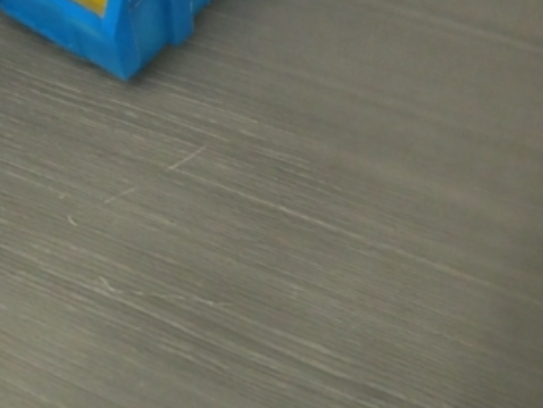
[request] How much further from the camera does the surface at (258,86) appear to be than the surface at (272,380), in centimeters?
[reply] 9.5 cm
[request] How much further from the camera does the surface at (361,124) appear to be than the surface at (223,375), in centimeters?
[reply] 8.2 cm
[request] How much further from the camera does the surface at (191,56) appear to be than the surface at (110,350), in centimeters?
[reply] 10.2 cm
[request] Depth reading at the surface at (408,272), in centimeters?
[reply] 38.8 cm
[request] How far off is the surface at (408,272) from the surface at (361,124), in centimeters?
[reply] 10.3 cm
